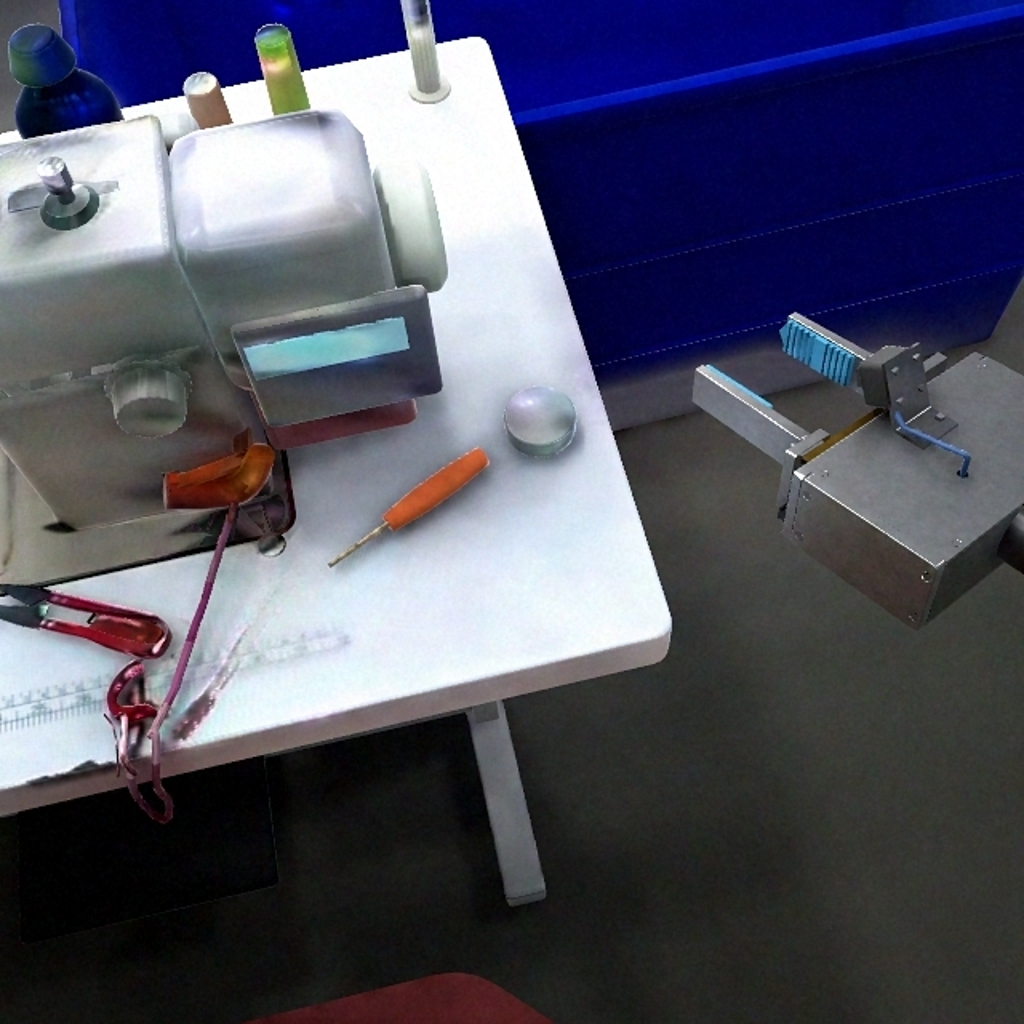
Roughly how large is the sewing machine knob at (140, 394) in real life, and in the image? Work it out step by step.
True span ≈ 4.3 cm
Edge pixels: (105, 394), (188, 394)
Span in pixels = 188 − 105 = 83 px
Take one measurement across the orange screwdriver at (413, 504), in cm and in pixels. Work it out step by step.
True span ≈ 11.8 cm
Edge pixels: (328, 566), (484, 454)
Span in pixels = √((484 − 328)² + (566 − 454)²) = 192 px
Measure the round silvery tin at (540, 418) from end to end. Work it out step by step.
True span ≈ 4.7 cm
Edge pixels: (540, 386), (540, 457)
Span in pixels = 457 − 386 = 71 px
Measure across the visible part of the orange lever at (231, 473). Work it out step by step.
True span ≈ 7.0 cm
Edge pixels: (167, 510), (273, 449)
Span in pixels = √((273 − 167)² + (510 − 449)²) = 122 px
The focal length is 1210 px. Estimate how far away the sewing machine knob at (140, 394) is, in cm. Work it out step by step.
Depth = focal length × true span / span in pixels = 1210 × 4.3 / 83 = 62.7 cm
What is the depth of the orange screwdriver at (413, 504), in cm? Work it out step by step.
Depth = focal length × true span / span in pixels = 1210 × 11.8 / 192 = 74.4 cm
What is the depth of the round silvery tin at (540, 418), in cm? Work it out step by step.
Depth = focal length × true span / span in pixels = 1210 × 4.7 / 71 = 80.1 cm
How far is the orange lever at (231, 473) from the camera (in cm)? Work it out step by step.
Depth = focal length × true span / span in pixels = 1210 × 7.0 / 122 = 69.4 cm
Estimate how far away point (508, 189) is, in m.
0.878
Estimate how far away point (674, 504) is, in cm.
156.8
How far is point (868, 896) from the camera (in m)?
1.312
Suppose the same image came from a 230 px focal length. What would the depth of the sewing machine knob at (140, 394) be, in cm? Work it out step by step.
Depth = focal length × true span / span in pixels = 230 × 4.3 / 83 = 11.9 cm
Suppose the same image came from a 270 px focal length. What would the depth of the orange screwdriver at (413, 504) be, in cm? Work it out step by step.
Depth = focal length × true span / span in pixels = 270 × 11.8 / 192 = 16.6 cm
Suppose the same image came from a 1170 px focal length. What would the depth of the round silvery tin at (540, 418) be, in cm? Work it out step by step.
Depth = focal length × true span / span in pixels = 1170 × 4.7 / 71 = 77.5 cm
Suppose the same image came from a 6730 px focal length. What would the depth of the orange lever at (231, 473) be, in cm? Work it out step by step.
Depth = focal length × true span / span in pixels = 6730 × 7.0 / 122 = 386.1 cm
